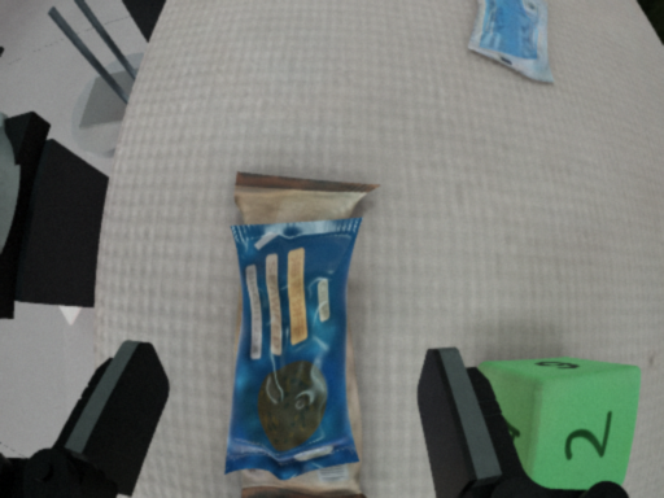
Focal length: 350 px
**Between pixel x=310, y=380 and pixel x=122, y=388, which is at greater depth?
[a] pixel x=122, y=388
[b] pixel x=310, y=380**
[b]

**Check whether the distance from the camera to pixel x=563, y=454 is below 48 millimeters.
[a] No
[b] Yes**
[a]

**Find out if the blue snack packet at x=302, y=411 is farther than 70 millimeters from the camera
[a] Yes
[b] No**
[a]

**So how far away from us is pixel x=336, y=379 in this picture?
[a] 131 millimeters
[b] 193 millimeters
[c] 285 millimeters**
[a]

